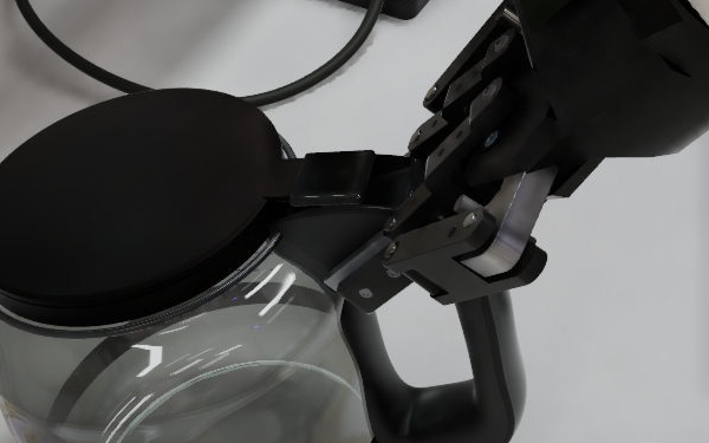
Operator: Is the spot at pixel [425, 427] nearer than 80 cm to the camera or not? Yes or no?
Robot: yes
Operator: what depth is the glass coffee carafe at [244, 382] at
In cm, please. No need to be exact.
Robot: 49 cm
Operator: Which is closer to the camera if you compare the spot at pixel [184, 108] and the spot at pixel [462, 201]?
Robot: the spot at pixel [462, 201]
